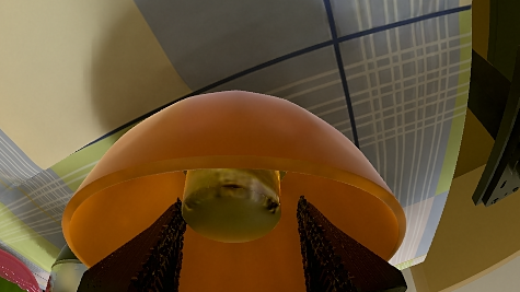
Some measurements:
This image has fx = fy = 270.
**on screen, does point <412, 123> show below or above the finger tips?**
Above

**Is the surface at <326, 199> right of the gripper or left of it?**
Right

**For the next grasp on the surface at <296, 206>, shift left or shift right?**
Right

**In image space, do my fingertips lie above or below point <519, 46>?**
Below

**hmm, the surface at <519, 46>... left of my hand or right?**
Right

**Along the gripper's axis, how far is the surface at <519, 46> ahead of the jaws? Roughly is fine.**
2 cm

